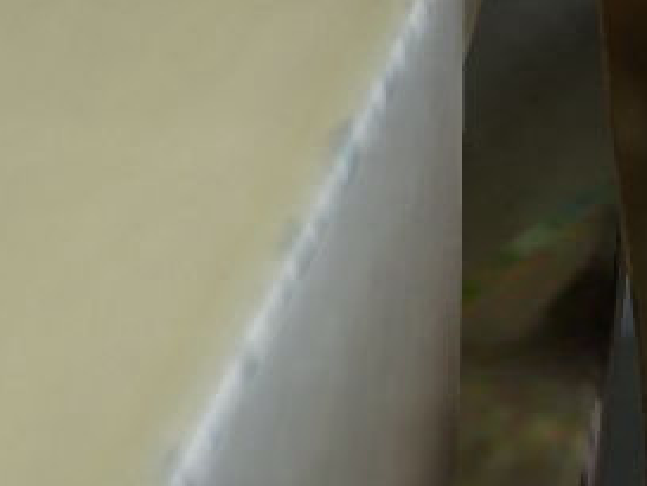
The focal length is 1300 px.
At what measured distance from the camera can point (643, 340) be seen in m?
0.223

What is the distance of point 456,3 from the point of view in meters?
0.154

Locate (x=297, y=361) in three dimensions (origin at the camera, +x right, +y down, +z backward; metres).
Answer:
(-0.002, 0.010, -0.113)

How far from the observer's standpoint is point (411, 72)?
0.450 feet

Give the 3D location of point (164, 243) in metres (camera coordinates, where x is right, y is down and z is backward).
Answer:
(-0.013, 0.000, -0.110)

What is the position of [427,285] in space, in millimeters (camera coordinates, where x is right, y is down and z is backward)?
(13, 5, -164)

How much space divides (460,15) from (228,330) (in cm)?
7.1

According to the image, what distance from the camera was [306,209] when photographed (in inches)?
4.45

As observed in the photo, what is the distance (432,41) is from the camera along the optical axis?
0.476 feet

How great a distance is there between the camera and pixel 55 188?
0.116 metres

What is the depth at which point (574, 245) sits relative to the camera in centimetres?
28.6

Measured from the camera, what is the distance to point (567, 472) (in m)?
0.236

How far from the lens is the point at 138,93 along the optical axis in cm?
12.7
